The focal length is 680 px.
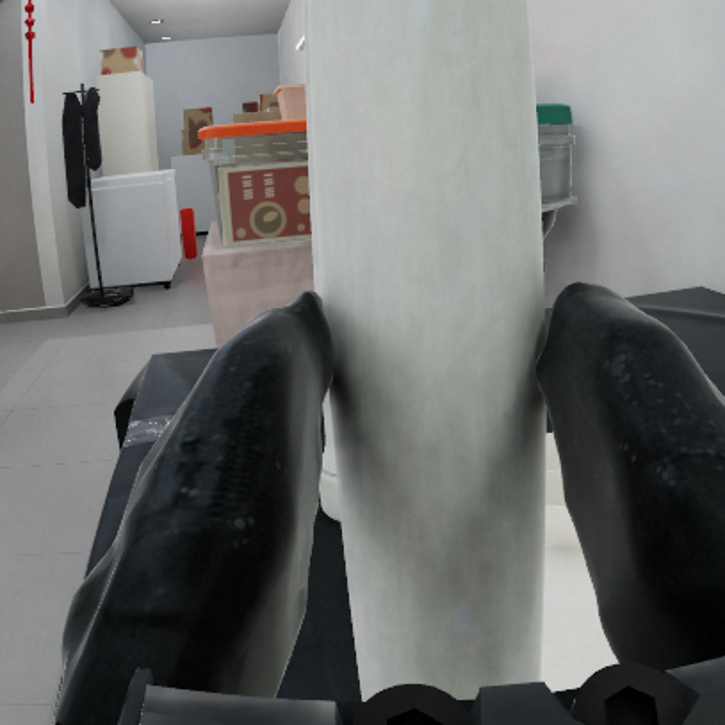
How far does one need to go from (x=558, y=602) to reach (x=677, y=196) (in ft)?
3.117

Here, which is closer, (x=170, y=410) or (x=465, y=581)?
(x=465, y=581)

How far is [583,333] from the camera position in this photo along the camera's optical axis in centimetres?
8.1

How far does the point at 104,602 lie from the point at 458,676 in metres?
0.075

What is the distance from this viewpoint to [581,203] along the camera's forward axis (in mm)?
1462

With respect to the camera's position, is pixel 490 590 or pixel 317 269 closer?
pixel 490 590

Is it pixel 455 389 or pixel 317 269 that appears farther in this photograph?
pixel 317 269

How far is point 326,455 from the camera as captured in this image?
1.664 feet

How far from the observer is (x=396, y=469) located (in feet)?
0.314

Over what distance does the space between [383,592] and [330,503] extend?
409 mm

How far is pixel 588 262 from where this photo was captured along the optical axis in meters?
1.477

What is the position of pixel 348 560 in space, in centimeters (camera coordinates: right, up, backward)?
(-0.3, -3.4, -11.3)

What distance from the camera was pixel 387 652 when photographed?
110mm

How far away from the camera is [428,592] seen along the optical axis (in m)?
0.101

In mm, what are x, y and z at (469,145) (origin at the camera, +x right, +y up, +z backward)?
(13, 27, -80)

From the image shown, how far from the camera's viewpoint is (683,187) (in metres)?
1.080

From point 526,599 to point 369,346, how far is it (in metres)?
0.052

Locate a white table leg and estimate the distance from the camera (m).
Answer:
(440,594), 0.101 m
